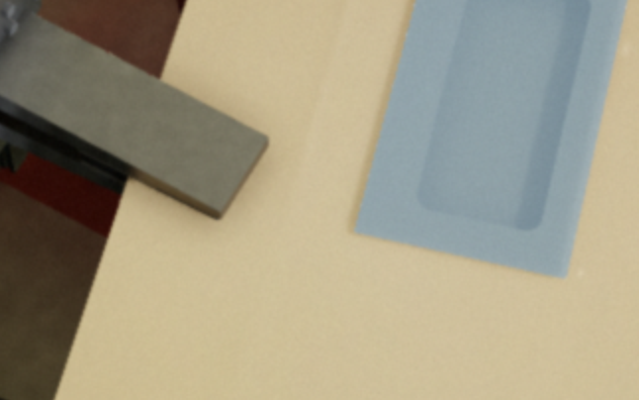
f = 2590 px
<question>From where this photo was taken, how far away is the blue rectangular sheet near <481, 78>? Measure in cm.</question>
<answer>roughly 64.9 centimeters</answer>
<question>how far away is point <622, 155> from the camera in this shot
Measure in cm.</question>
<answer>roughly 64.2 centimeters</answer>
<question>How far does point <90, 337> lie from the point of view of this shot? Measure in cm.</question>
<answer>roughly 61.7 centimeters</answer>
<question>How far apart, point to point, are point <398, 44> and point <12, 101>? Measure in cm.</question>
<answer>roughly 9.9 centimeters</answer>
